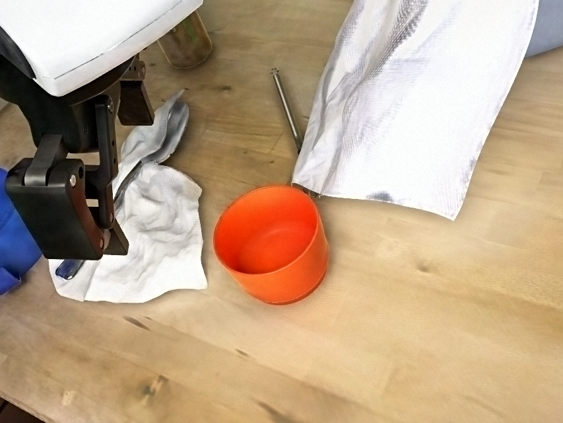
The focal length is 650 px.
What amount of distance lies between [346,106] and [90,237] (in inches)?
7.77

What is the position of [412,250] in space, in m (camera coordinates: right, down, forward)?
(0.091, 0.027, 0.445)

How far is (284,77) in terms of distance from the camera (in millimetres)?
598

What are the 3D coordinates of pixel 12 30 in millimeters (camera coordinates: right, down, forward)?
(-80, -54, 196)

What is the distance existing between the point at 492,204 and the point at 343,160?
0.376 ft

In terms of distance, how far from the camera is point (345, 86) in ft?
1.496

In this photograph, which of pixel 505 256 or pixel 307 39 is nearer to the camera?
pixel 505 256

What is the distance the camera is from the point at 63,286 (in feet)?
1.694

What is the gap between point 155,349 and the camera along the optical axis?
45.9 centimetres

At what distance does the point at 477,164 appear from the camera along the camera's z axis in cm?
47.3

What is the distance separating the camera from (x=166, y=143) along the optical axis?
1.919 ft

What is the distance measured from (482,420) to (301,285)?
139 mm

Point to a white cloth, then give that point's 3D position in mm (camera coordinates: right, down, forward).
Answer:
(410, 65), at (80, -90, 398)

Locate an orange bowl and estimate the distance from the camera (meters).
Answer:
[252,240], 0.478 meters

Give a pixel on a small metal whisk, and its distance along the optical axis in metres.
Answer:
(280, 84), 0.582 metres

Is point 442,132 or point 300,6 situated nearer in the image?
point 442,132

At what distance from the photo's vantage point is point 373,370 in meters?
0.401

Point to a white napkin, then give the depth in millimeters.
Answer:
[169,196], 532 millimeters

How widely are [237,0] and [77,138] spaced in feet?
1.480

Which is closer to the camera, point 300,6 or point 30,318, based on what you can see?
point 30,318

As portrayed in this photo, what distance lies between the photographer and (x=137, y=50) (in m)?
0.216
